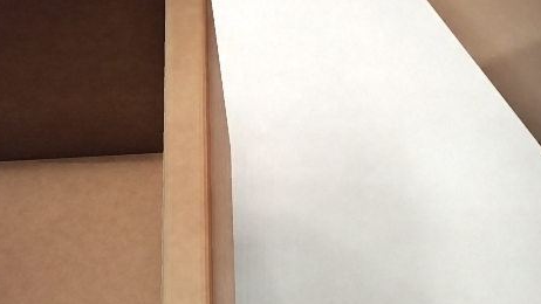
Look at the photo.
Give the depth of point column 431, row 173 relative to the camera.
18.9 cm
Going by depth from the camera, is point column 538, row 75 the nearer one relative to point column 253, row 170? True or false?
false
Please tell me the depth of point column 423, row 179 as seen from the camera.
18.9 cm
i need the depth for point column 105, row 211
16.7 cm
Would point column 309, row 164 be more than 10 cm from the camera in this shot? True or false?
true
